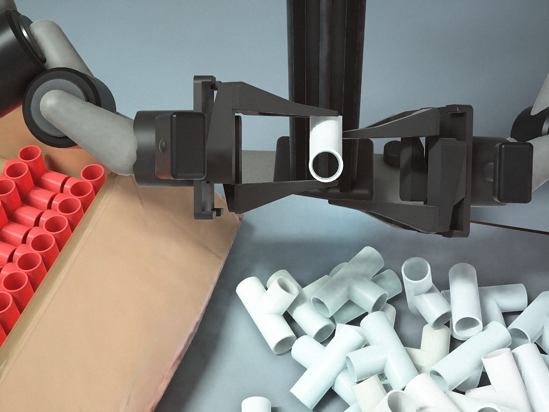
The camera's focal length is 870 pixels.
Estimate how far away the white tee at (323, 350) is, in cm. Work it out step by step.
Physical size ≈ 7.2 cm
Endpoints: (290, 392), (345, 324)
Apparent size = √((345 − 290)² + (392 − 324)²) = 87 px
Depth = focal length × physical size / apparent size = 870 × 7.2 / 87 = 72.0 cm
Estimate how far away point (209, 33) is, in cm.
208.0
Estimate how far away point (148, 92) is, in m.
1.942
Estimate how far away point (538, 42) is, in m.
2.020
